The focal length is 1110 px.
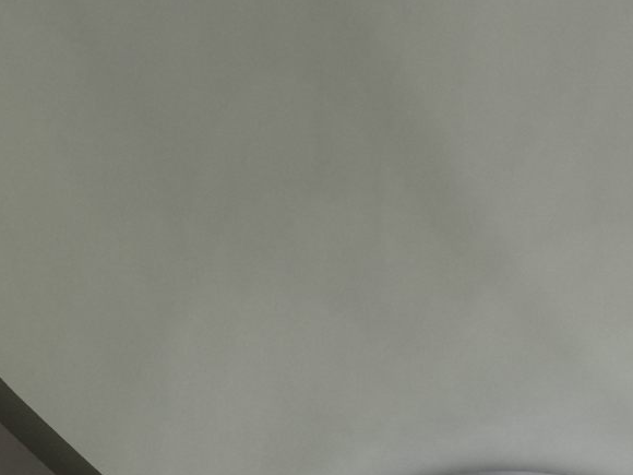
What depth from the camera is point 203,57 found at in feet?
0.26

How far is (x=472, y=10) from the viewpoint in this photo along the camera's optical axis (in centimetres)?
9.1

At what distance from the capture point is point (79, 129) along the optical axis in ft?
0.23

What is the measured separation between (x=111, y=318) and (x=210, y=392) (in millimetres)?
19

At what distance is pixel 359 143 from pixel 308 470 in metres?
0.04

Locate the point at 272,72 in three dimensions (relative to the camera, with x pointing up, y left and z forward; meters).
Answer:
(0.013, 0.003, 0.086)

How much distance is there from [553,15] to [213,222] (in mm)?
33

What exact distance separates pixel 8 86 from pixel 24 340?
1.4 cm

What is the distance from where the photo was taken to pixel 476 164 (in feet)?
0.33

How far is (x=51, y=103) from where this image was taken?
6.7cm

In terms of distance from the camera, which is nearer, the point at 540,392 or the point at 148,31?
the point at 148,31

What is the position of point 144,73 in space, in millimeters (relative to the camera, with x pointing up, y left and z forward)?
(11, 12, 76)

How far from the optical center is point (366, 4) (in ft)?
0.29

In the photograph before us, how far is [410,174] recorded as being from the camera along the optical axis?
98mm

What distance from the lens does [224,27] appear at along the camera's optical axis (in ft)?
0.26

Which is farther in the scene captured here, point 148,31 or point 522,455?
point 522,455

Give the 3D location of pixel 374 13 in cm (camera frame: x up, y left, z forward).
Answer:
(1.8, -0.5, 8.8)

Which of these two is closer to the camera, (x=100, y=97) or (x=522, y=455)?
(x=100, y=97)

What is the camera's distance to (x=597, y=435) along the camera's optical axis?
118mm

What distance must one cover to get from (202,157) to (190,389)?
0.02 m

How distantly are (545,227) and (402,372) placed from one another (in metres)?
0.02
